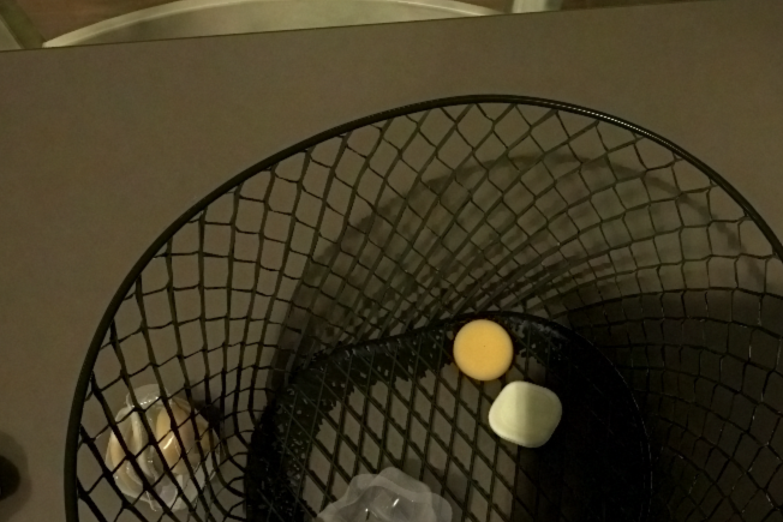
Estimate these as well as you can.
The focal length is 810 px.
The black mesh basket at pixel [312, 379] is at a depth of 31.2 centimetres.
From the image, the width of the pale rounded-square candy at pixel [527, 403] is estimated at 2.4 centimetres.
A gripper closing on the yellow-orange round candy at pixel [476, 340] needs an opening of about 2.4 centimetres.
